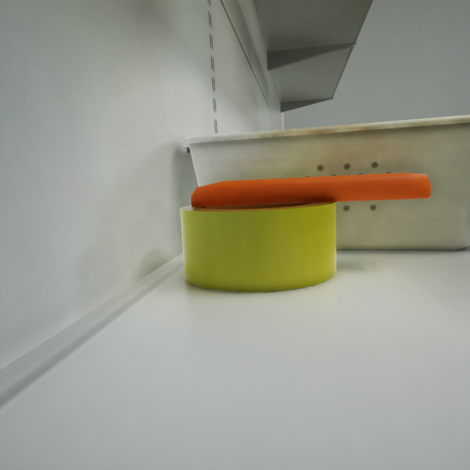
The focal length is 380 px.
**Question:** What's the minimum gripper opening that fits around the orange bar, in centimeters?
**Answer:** 1.6 centimetres

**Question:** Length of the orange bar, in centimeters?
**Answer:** 14.6 centimetres

